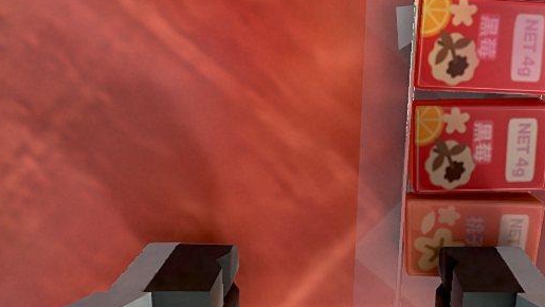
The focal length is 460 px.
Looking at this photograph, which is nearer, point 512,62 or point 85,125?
point 512,62

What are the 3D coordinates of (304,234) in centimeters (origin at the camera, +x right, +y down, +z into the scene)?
(0.7, 1.6, 9.5)

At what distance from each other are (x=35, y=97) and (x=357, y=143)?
6.0cm

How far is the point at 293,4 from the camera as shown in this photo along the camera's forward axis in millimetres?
82

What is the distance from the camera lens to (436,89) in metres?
0.074

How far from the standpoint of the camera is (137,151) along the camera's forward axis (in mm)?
95

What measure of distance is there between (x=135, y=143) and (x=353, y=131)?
0.041 meters

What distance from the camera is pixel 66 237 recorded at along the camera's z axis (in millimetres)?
102

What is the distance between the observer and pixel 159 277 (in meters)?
0.076

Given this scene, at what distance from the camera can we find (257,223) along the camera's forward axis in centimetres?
9.6

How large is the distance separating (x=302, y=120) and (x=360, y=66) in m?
0.015

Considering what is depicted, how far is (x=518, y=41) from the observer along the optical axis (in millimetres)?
69

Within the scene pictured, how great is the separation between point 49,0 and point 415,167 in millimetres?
71

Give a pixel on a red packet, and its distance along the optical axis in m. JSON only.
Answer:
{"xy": [458, 60], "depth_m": 0.072}

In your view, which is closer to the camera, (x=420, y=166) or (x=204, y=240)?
(x=420, y=166)

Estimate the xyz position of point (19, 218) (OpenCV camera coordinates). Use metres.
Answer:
(-0.047, 0.012, 0.103)

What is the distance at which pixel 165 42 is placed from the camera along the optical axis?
88 millimetres

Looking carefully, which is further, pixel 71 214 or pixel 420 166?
pixel 71 214
